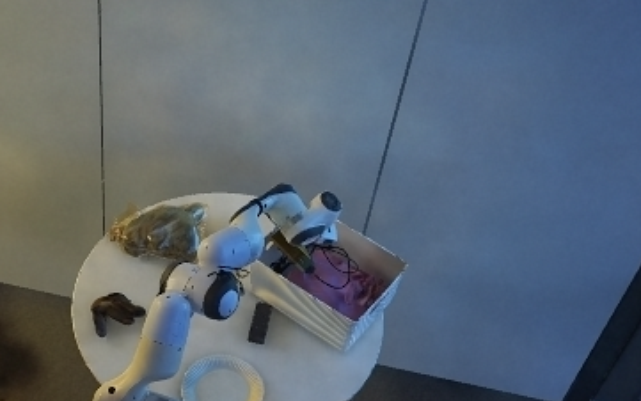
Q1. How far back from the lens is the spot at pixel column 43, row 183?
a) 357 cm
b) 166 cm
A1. a)

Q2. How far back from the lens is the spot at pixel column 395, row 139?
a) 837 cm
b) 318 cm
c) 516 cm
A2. b)

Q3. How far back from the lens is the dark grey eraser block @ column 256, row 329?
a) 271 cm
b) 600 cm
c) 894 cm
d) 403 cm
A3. a)

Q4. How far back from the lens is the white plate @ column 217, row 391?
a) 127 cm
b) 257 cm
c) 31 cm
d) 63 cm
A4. b)

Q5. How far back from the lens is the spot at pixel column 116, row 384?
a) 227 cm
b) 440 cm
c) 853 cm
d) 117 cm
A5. a)

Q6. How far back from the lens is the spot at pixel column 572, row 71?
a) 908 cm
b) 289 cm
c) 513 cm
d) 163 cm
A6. b)

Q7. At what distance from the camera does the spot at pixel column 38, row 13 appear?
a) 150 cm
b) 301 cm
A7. b)

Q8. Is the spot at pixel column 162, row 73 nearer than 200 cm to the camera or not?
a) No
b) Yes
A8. a)

